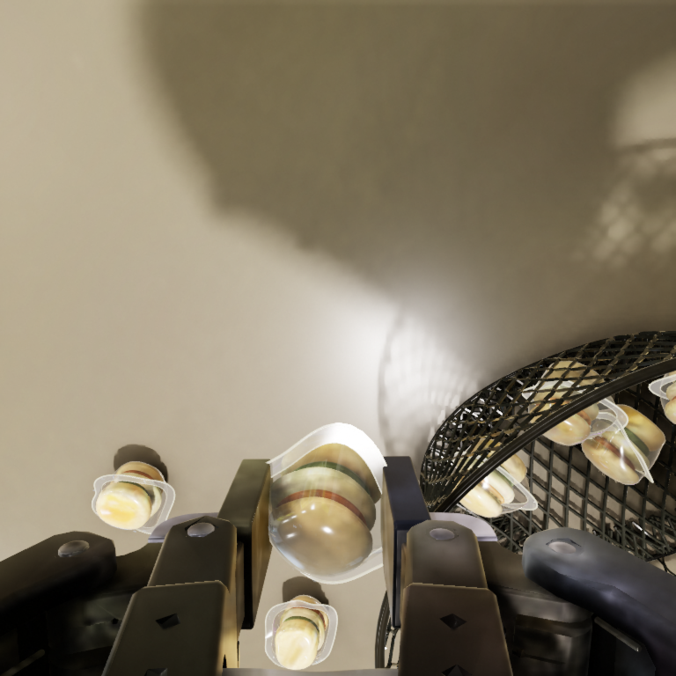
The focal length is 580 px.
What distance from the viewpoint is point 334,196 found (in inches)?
9.47

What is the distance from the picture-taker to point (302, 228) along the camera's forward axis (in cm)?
24.6

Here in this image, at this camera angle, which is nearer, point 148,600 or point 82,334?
point 148,600

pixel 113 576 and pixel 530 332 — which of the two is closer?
pixel 113 576

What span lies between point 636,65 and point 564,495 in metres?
0.184

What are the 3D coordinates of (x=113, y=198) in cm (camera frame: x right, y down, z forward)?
(-9.6, -6.0, 25.0)

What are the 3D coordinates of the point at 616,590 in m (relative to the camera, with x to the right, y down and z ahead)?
(0.038, 0.035, 0.080)

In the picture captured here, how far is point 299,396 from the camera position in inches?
10.67

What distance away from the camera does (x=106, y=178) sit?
9.76 inches

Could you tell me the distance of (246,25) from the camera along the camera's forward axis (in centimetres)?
22.4

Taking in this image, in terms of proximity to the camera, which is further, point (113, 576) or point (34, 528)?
point (34, 528)

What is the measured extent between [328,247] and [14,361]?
0.163m

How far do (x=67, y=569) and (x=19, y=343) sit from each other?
0.224 m

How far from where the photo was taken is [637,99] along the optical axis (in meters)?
0.218

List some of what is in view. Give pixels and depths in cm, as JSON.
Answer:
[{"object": "black wire mesh basket", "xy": [433, 503], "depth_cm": 19.0}]

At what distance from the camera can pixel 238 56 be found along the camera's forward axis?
0.227 metres

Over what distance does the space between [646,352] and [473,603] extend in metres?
0.157

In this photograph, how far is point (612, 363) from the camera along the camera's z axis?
0.649 ft
